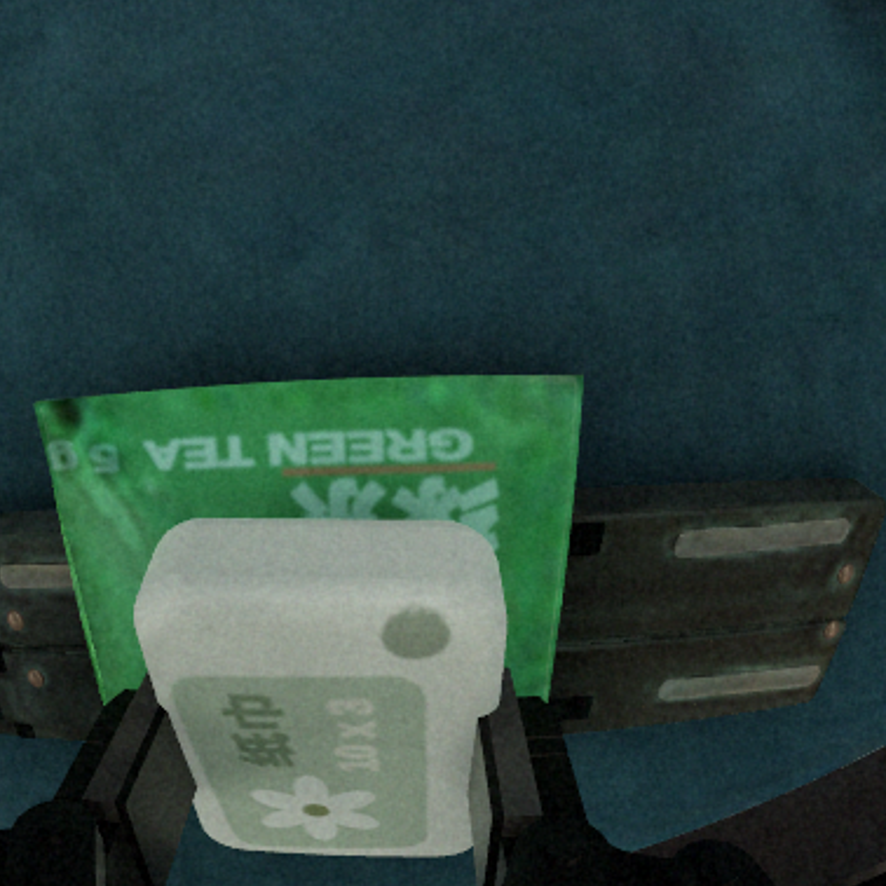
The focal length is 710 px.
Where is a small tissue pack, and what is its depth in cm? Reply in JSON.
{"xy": [249, 626], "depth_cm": 9.1}
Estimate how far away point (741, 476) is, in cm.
15.0
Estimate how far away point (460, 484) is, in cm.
12.3
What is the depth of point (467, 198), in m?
0.127
